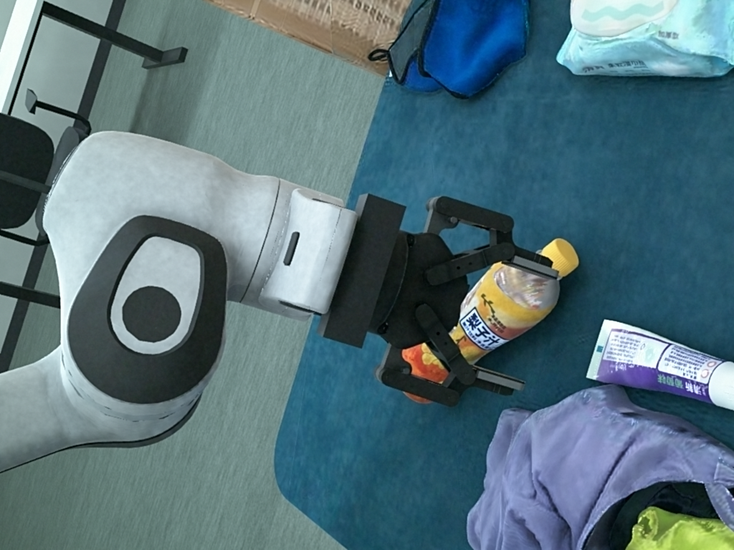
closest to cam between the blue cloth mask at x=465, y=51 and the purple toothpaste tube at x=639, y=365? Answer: The purple toothpaste tube.
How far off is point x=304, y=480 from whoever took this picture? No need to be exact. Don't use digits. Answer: One hundred four centimetres.
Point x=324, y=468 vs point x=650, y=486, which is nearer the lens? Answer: Point x=650, y=486.
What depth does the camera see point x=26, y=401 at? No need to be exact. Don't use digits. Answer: Fifty-six centimetres.
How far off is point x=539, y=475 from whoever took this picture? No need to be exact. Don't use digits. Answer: Sixty-two centimetres.
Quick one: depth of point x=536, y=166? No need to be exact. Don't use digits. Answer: Eighty-four centimetres.
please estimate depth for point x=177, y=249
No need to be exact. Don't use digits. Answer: Forty-nine centimetres.
